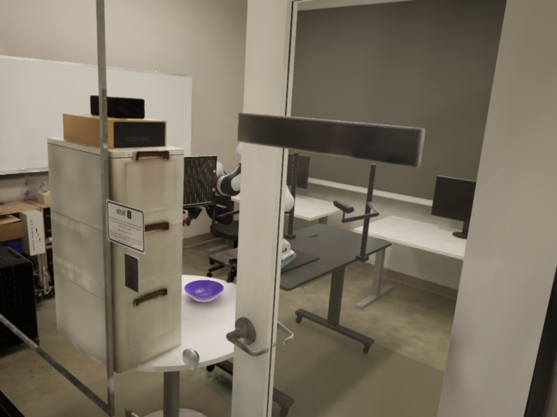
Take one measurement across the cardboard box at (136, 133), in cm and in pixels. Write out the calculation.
Actual size ≈ 10.2 cm
Edge pixels: (136, 119), (136, 147)
Apparent size = 147 − 119 = 28 px
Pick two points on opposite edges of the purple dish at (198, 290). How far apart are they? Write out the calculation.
Actual size ≈ 18.7 cm
Edge pixels: (185, 291), (222, 291)
Apparent size = 222 − 185 = 37 px
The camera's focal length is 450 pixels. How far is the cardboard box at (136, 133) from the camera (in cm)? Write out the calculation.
Distance = focal length × actual size / apparent size = 450 × 10.2 / 28 = 163.9 cm
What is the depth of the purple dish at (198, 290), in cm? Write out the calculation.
Distance = focal length × actual size / apparent size = 450 × 18.7 / 37 = 227.4 cm
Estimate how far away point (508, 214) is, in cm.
85.3
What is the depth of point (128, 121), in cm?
158.1
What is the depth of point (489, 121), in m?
0.857
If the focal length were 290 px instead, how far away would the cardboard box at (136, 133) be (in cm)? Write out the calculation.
Distance = focal length × actual size / apparent size = 290 × 10.2 / 28 = 105.6 cm
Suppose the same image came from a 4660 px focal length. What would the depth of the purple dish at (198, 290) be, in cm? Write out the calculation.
Distance = focal length × actual size / apparent size = 4660 × 18.7 / 37 = 2355.2 cm
